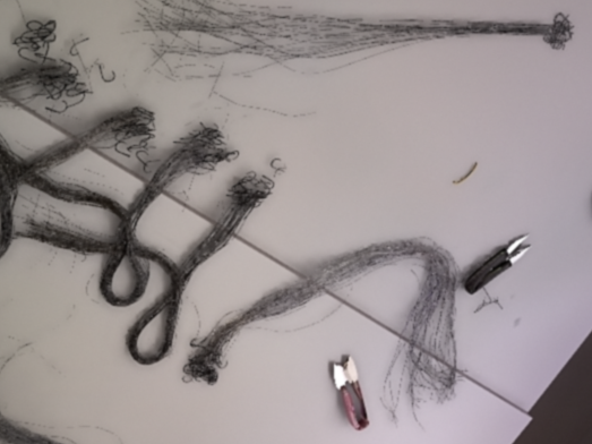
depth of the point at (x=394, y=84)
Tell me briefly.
Estimated at 38.8 inches.

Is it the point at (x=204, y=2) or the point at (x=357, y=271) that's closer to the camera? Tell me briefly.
The point at (x=204, y=2), I think.

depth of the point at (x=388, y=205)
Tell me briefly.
That's 41.4 inches.

